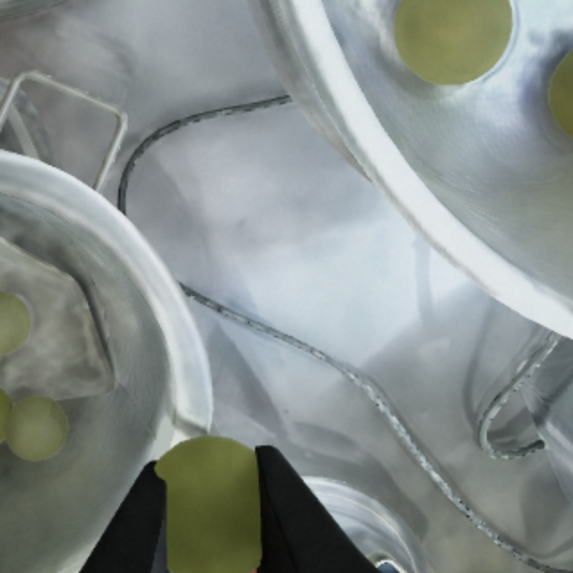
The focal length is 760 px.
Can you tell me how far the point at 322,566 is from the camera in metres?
0.075

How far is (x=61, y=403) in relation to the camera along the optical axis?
24.9cm

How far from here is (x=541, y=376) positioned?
1.211 ft

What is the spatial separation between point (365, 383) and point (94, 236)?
0.198 m

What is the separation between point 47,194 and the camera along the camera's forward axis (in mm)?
174

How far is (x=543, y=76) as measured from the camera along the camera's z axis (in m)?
0.275

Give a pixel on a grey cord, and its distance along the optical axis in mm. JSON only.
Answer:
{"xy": [245, 320], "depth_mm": 324}

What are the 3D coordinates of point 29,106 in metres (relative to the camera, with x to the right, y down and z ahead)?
(-0.082, -0.057, 0.229)

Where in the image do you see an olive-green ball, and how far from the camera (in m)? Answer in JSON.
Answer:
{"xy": [473, 27], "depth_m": 0.224}

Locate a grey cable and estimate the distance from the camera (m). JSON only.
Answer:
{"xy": [503, 392], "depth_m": 0.361}

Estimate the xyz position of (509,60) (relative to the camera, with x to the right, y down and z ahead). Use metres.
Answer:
(0.076, -0.079, 0.269)

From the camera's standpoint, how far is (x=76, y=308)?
9.13 inches

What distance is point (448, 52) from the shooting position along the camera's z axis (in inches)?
8.96

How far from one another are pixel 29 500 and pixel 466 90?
0.648 ft

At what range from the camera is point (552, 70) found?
0.903 feet

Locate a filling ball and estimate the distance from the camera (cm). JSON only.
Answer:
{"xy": [214, 484], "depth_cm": 10.0}
